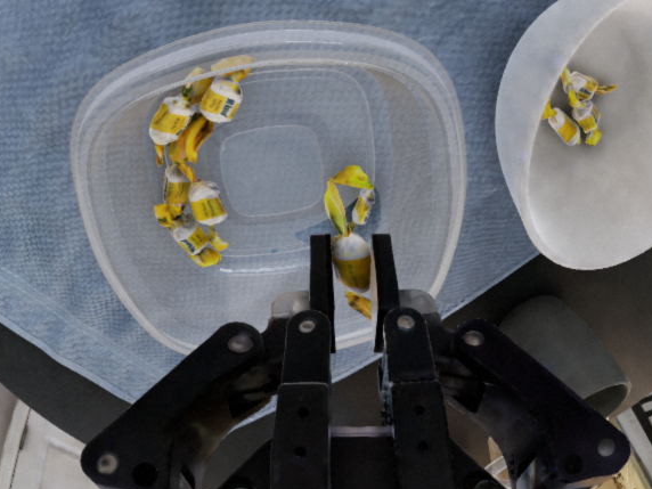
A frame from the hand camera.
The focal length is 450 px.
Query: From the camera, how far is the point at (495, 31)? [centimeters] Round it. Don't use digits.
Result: Twenty centimetres.
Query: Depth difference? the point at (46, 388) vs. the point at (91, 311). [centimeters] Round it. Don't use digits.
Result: Seven centimetres.
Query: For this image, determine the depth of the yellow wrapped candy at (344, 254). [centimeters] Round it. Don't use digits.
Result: Fifteen centimetres.
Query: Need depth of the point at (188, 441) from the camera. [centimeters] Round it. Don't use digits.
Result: Ten centimetres.
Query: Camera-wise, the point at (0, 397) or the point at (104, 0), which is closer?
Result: The point at (104, 0).
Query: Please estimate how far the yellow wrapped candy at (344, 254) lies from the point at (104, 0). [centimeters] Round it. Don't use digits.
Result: Sixteen centimetres.
